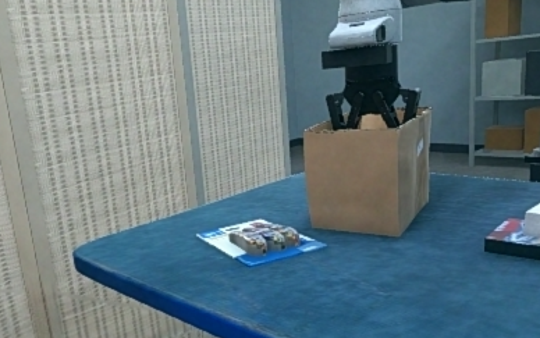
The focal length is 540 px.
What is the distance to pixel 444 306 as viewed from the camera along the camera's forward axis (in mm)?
575

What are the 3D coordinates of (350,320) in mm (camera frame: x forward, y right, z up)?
(550, 76, -151)

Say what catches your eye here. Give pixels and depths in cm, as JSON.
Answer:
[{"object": "cardboard box", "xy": [358, 171], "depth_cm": 78.4}]

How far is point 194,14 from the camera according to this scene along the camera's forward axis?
1.508m

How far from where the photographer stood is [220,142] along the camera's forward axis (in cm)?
163.6

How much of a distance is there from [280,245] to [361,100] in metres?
0.267

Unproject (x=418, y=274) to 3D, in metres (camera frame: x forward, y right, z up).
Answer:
(0.657, 0.165, -0.123)

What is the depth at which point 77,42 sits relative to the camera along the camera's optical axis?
1.176m

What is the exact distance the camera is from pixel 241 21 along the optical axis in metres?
1.685

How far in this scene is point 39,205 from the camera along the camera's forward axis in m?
1.104

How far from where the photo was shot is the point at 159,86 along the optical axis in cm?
140.8

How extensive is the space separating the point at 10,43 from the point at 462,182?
3.001ft

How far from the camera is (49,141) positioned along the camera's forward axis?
112.2 centimetres

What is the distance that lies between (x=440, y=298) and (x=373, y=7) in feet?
1.369
